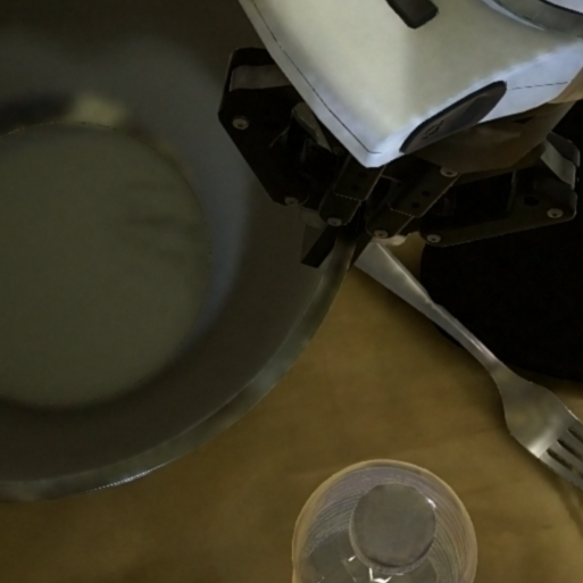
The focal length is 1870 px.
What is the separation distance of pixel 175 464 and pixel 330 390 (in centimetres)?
7.4

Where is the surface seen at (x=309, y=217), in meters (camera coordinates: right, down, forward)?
(0.007, -0.026, 0.667)

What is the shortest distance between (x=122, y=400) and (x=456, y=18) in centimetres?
34.1

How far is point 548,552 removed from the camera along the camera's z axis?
794mm

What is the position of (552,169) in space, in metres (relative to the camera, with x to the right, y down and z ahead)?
(0.088, -0.041, 0.625)

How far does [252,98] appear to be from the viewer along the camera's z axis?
60.6 centimetres

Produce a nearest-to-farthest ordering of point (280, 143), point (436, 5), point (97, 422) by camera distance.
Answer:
point (436, 5) < point (280, 143) < point (97, 422)

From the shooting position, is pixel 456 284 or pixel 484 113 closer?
pixel 484 113

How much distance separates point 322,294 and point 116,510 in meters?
0.19

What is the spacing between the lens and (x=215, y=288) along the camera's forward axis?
31.59 inches

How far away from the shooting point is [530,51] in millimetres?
490

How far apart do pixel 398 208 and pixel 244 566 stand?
0.22 meters

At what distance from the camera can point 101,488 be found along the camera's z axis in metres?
0.65

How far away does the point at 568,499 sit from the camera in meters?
0.80

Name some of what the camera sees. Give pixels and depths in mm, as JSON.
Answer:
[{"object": "metal fork", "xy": [538, 416], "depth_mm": 808}]

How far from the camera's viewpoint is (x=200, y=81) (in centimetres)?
80.1

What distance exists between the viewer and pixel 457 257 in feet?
2.69

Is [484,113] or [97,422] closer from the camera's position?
[484,113]
